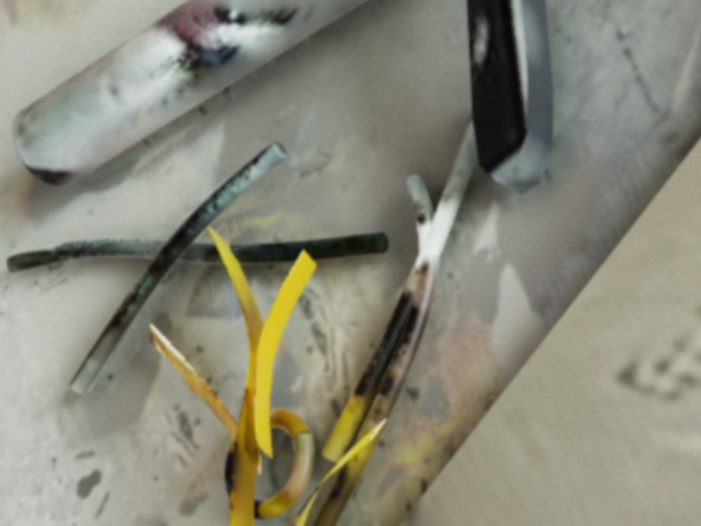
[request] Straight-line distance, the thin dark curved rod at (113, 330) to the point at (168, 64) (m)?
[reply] 0.063
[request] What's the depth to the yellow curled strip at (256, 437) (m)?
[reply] 0.363
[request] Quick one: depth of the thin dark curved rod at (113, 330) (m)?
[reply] 0.418
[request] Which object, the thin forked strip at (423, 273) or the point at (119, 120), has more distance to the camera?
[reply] point at (119, 120)
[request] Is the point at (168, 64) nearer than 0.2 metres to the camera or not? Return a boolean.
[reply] false
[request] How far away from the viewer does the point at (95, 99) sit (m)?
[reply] 0.425
